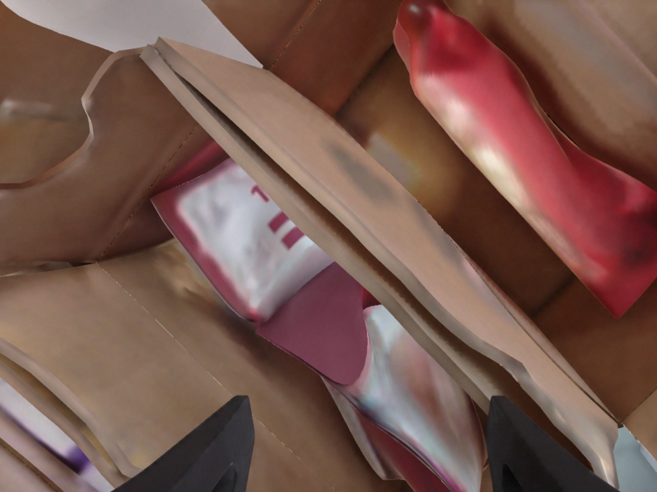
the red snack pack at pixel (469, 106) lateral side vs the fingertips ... right
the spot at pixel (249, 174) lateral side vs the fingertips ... left
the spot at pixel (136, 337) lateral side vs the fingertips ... left
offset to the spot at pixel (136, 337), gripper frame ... left by 10.6 cm; down by 4.0 cm; forward by 8.6 cm
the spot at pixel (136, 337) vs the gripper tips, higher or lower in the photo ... higher
